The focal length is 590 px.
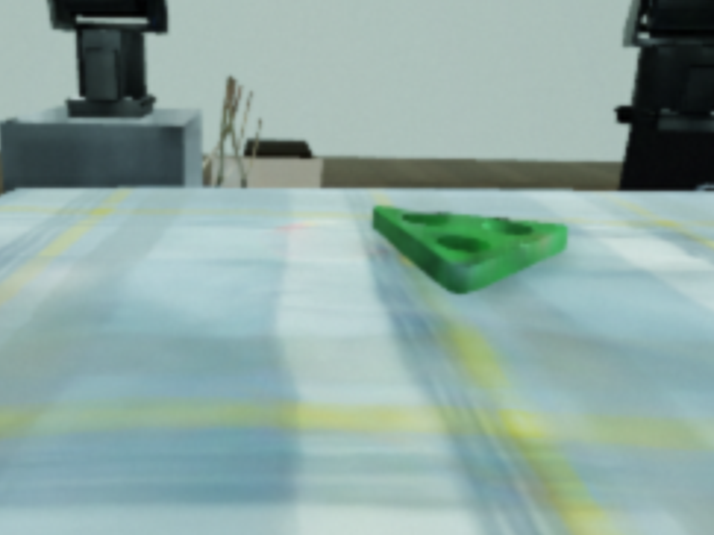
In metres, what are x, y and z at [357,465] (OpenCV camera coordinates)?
(-0.001, 0.024, 0.076)

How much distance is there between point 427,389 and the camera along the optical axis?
9.2 cm

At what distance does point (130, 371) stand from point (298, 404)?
1.09 inches

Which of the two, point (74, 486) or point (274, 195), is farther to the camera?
point (274, 195)

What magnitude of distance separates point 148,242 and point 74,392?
0.234 ft

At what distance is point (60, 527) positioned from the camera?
6.2 centimetres

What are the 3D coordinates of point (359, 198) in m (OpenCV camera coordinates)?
(-0.002, -0.026, 0.209)

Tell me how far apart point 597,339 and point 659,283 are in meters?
0.047

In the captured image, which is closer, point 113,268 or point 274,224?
point 113,268

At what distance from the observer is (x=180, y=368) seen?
93 millimetres

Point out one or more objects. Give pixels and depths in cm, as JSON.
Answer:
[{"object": "green triangle block", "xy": [445, 254], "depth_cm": 13.8}]

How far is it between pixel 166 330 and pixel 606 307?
9.0cm

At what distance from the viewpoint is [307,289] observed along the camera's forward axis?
0.421ft

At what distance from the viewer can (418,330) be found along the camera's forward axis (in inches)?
4.28

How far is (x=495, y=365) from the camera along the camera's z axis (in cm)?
9.9

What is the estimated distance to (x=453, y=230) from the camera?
156mm

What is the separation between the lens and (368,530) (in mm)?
67

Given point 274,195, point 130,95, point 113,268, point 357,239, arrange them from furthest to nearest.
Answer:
1. point 130,95
2. point 274,195
3. point 357,239
4. point 113,268
